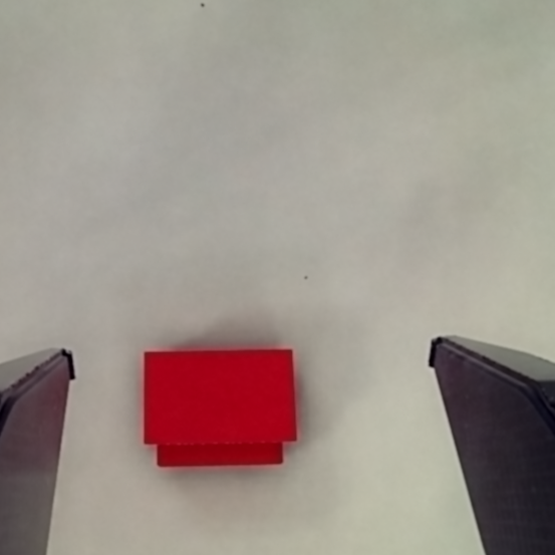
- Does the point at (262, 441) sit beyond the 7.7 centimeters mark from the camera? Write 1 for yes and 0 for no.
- 1
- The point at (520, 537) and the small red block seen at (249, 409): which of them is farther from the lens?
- It would be the small red block seen at (249, 409).
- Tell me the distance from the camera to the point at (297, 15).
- About 17.8 centimeters.
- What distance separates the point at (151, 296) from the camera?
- About 15.6 centimeters.
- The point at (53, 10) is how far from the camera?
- Looks like 17.1 centimeters.
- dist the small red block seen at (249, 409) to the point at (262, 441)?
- 0.7 centimeters or so.
